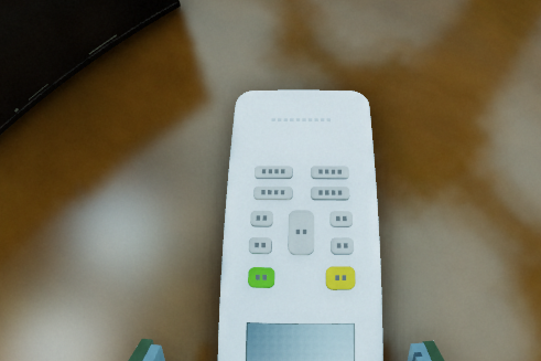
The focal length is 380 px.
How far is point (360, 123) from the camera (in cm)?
14.7
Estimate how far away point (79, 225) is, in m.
0.150
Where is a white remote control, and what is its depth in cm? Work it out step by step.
Position in the image: (281, 248)
Edge pixels: (221, 266), (379, 266)
Size in the image = 379 - 221 = 158 px
Physical size ≈ 5.4 cm
Depth = focal length · physical size / size in the image = 380 · 5.4 / 158 = 13.0 cm
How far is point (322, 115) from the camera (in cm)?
14.9
